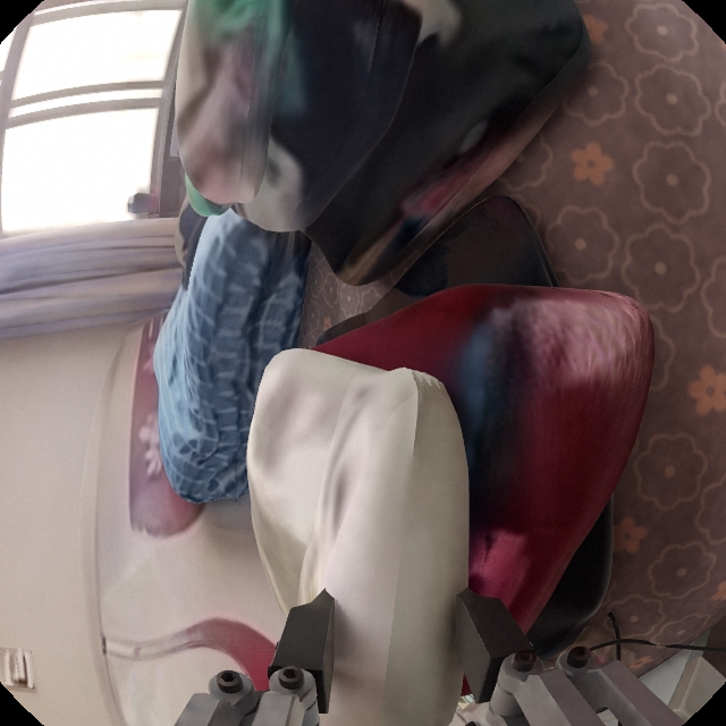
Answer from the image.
The z-distance from the camera to the point at x=203, y=165 is 147 millimetres.
The point at x=281, y=57 sits 118 millimetres from the camera.
Weighing the point at x=509, y=102 against the point at x=296, y=452 for camera distance, the nearer is the point at x=509, y=102.
The point at x=300, y=479 lies at roughly 189 millimetres from the camera.
Ranking the point at x=391, y=91 and the point at x=211, y=312 by depth, the farther comes out as the point at x=211, y=312.
